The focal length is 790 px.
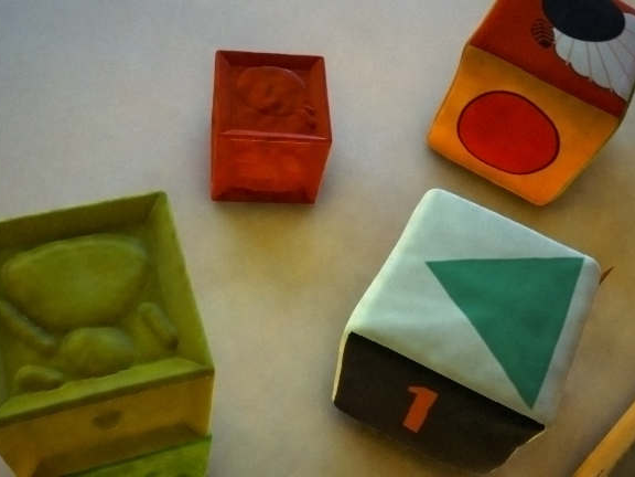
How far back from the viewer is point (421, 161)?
0.433 metres

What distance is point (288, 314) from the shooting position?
37.5cm

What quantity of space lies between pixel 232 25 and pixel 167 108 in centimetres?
7.3

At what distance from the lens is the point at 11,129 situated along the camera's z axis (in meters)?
0.403

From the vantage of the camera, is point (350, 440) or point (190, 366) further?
point (350, 440)

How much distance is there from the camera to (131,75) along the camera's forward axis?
433 millimetres

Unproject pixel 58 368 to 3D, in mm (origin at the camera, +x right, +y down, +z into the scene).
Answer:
(-61, 30, 183)

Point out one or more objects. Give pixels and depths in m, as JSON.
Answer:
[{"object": "multicoloured patterned cube", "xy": [524, 110], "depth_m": 0.381}, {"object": "yellow cube", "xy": [64, 398], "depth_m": 0.177}, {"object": "red cube", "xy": [281, 134], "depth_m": 0.365}, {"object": "green triangle cube", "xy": [437, 385], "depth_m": 0.290}]

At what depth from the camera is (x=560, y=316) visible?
0.982ft

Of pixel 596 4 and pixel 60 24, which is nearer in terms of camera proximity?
pixel 596 4

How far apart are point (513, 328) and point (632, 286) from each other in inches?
5.93

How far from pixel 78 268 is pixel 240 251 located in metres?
0.195

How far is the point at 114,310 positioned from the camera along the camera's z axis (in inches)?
7.51

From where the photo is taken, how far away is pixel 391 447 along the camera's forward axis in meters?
0.350

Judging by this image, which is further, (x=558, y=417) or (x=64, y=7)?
(x=64, y=7)

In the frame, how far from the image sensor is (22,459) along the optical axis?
200mm

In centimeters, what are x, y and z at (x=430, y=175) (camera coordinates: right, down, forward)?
(6.1, -3.4, 43.0)

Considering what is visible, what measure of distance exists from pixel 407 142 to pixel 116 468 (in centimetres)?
26.1
